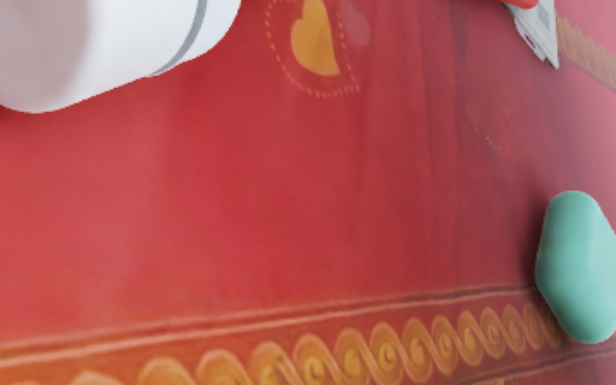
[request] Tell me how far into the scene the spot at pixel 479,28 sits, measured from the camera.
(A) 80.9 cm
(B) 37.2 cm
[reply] B
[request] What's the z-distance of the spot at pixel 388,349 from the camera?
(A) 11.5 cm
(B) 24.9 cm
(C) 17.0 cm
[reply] B
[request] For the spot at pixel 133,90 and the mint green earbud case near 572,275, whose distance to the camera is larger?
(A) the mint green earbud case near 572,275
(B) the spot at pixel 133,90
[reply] A
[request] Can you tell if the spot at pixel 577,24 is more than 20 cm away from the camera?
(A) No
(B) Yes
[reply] B
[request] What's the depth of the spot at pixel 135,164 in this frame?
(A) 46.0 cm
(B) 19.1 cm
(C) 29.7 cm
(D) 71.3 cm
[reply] B
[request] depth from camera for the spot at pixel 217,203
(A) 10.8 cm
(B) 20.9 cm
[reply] B
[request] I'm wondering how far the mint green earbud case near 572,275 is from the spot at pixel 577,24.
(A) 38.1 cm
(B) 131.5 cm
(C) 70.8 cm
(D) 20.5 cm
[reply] D
